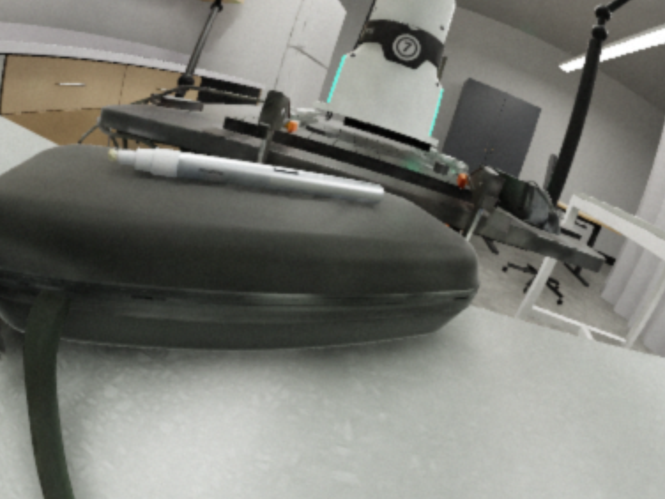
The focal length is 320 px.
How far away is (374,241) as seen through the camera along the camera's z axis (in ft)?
0.396

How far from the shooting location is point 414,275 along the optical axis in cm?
12.6

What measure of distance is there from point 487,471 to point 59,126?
113.6 centimetres

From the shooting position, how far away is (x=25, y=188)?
0.070 metres

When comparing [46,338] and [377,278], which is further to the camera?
[377,278]

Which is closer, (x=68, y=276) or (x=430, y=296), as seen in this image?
(x=68, y=276)

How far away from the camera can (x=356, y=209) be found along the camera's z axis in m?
0.148

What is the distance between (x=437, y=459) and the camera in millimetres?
95

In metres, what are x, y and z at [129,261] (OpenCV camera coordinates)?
(-0.058, 0.005, 0.080)

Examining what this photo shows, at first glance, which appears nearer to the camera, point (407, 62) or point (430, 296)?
point (430, 296)

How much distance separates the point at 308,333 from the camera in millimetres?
118

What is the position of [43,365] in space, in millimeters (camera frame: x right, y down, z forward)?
(-76, 33, 58)

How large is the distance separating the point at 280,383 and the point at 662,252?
1.002m

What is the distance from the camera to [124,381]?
0.292 ft

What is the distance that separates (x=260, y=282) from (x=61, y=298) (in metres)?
0.063

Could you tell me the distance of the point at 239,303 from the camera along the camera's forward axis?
9.8cm

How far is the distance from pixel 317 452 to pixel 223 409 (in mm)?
33
